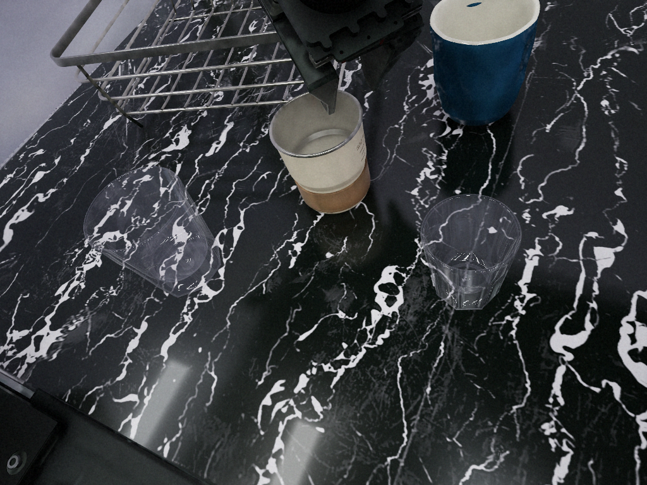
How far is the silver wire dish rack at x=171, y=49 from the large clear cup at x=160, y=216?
~16.0cm.
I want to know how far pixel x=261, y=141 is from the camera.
~49.1cm.
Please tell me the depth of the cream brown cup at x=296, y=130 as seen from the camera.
~40.1cm.
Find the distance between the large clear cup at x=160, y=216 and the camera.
~40.4cm.
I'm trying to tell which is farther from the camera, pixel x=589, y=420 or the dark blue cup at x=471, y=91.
The dark blue cup at x=471, y=91.
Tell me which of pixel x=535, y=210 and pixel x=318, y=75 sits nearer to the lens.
Pixel x=318, y=75.
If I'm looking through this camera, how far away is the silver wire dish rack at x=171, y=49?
~42.0cm.
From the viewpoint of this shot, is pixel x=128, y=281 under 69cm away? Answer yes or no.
Yes.
